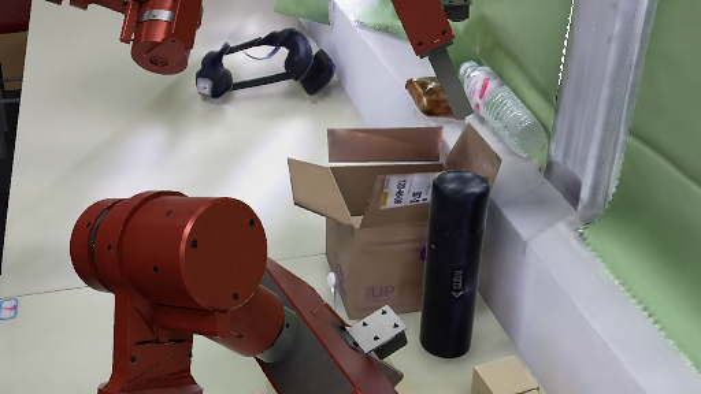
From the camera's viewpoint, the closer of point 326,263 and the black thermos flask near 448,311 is the black thermos flask near 448,311.
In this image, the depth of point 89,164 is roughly 52.8 inches.
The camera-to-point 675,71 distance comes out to 32.9 inches.
